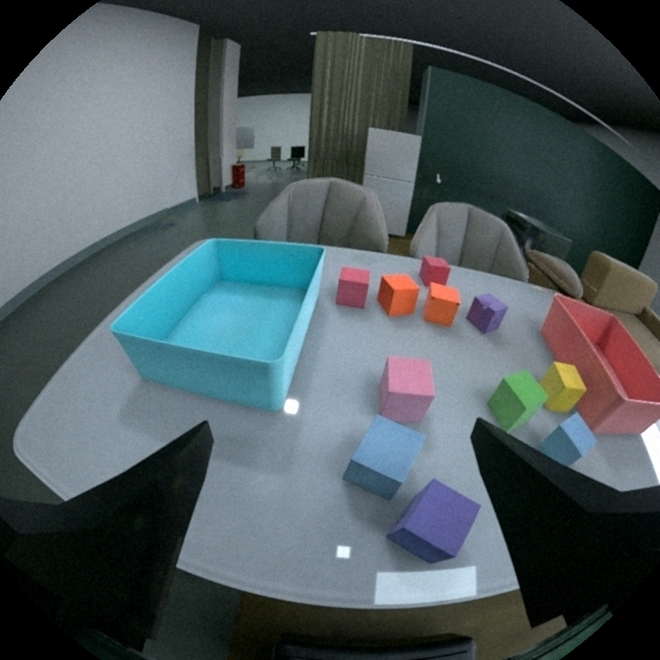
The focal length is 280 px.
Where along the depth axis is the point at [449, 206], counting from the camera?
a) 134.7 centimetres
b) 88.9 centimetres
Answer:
b
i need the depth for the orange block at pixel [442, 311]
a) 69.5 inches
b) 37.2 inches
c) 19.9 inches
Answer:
c
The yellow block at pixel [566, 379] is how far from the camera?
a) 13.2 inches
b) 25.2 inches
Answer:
a
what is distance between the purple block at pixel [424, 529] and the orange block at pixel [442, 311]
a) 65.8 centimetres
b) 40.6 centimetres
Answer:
b
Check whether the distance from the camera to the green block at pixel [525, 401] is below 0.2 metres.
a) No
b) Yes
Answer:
a
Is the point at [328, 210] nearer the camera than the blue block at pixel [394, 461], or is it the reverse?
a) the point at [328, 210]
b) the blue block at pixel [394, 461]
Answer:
b
